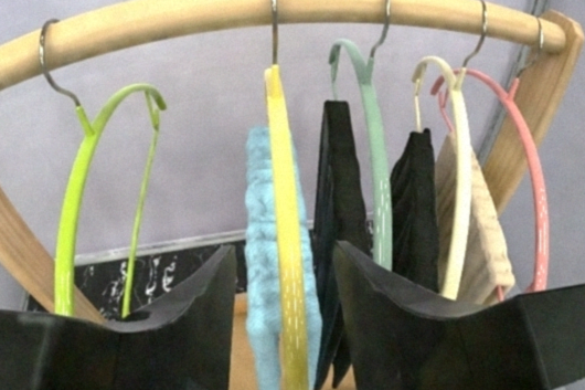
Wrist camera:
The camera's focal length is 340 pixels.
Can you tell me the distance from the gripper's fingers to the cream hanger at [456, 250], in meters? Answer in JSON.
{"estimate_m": 0.133}
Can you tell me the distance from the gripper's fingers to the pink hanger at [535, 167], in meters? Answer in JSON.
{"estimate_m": 0.215}
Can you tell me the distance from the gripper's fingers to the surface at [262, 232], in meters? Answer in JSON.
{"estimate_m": 0.121}
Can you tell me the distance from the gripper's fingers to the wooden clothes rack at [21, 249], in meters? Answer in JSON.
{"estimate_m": 0.262}
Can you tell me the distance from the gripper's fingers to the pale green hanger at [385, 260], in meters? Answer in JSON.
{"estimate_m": 0.084}
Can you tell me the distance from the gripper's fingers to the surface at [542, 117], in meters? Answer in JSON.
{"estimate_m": 0.299}
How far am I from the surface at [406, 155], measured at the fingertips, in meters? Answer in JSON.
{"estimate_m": 0.299}
